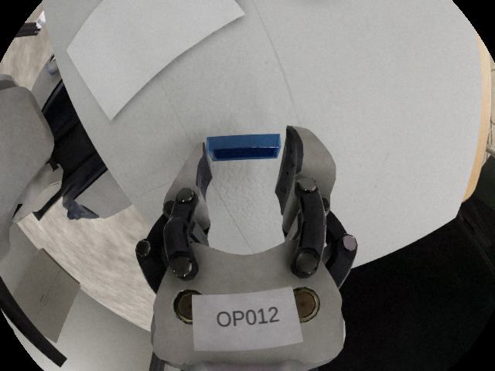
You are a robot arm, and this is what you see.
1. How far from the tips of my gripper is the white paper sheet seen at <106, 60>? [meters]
~0.147 m.
